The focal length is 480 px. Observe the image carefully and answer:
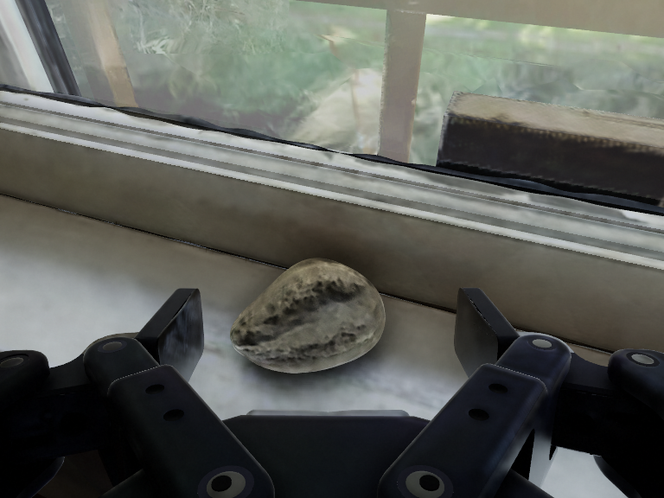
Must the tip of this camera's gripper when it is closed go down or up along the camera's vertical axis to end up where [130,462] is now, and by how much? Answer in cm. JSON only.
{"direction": "down", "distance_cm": 1.9}

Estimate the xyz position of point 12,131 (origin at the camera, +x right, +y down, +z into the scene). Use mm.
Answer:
(-155, -57, 233)

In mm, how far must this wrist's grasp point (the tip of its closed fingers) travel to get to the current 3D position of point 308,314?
14

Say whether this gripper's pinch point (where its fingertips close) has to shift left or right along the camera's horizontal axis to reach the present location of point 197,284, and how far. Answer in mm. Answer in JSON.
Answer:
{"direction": "left", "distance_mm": 60}

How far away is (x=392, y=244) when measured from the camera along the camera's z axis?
19.6 centimetres

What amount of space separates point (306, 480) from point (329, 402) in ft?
0.349

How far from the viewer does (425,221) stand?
0.598 feet

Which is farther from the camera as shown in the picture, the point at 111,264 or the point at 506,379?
the point at 111,264

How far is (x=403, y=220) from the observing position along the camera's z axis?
186 millimetres

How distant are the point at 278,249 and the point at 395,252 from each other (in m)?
0.056

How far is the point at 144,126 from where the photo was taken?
0.726 feet

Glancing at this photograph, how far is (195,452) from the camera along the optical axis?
2.62 inches

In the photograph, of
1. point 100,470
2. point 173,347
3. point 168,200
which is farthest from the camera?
point 100,470

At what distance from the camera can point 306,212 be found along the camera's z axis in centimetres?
20.1

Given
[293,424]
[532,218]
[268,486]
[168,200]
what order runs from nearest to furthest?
1. [268,486]
2. [293,424]
3. [532,218]
4. [168,200]

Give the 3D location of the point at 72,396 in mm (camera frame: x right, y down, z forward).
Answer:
(-54, 30, 100)

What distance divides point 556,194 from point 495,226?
0.086ft

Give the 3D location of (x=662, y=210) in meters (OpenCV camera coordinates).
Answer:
(0.117, -0.014, 0.171)

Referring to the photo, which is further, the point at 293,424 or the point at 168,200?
the point at 168,200

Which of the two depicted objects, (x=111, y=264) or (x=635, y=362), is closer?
(x=635, y=362)

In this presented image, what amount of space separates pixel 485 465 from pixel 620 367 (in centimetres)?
5.1

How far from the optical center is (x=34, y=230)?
0.246m

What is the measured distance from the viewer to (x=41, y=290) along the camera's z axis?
0.215m

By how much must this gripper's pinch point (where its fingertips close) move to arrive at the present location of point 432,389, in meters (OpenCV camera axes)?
(0.038, 0.033, 0.016)

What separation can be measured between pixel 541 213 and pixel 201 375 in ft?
0.462

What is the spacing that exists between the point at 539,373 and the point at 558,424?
1.8 centimetres

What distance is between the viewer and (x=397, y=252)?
198 millimetres
